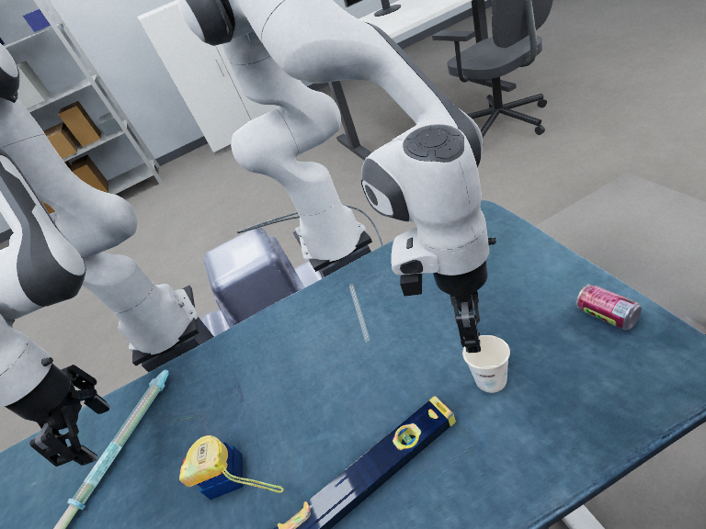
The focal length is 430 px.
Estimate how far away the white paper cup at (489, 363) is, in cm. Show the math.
Actual size ≈ 7.0 cm
Endpoints: (471, 372), (510, 353)
Size in the image = √((510 − 471)² + (372 − 353)²) = 43 px
Distance from the camera = focal length × actual size ÷ size in the image = 430 × 7.0 ÷ 43 = 70.0 cm
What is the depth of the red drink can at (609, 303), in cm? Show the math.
Actual size ≈ 5.1 cm
Endpoints: (602, 320), (614, 293)
Size in the image = √((614 − 602)² + (320 − 293)²) = 30 px
Distance from the camera = focal length × actual size ÷ size in the image = 430 × 5.1 ÷ 30 = 73.1 cm
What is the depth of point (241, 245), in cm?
128.0
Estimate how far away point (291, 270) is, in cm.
132.1
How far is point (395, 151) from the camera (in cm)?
52.8
